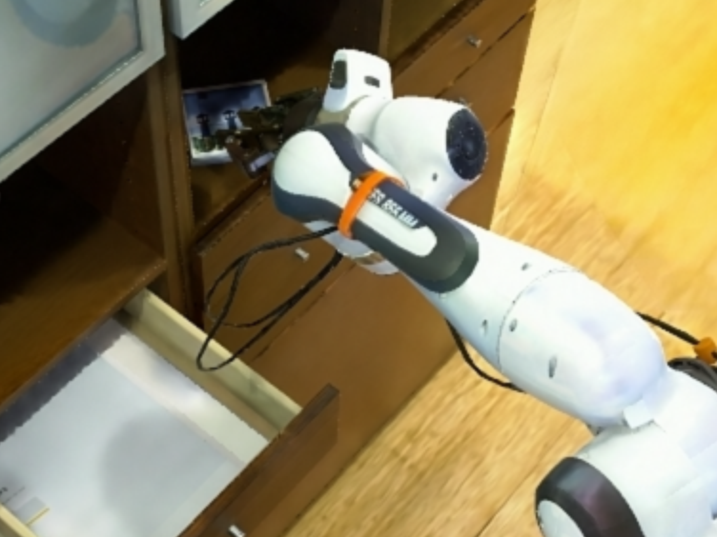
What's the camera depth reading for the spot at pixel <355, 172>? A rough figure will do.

4 ft

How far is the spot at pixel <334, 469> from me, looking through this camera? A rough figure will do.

8 ft

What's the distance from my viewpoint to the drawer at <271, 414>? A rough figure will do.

5 ft

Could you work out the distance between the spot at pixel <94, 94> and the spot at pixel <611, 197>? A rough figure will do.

6 ft

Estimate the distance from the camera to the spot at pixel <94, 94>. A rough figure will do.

4 ft

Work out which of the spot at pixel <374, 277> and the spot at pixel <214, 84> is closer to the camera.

the spot at pixel <214, 84>

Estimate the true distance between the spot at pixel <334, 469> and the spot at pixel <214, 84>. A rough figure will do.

3 ft

